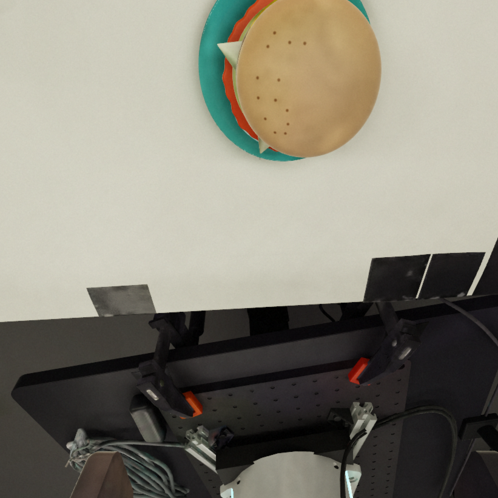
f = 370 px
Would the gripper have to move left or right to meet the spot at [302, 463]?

right

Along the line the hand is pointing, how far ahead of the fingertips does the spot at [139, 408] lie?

around 22.0 cm

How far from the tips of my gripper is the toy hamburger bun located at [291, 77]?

around 13.8 cm

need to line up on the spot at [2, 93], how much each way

16.2 cm to the left, 7.6 cm up

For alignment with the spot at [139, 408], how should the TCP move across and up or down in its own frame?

15.7 cm to the left, 24.9 cm down

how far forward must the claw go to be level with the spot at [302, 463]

around 19.6 cm

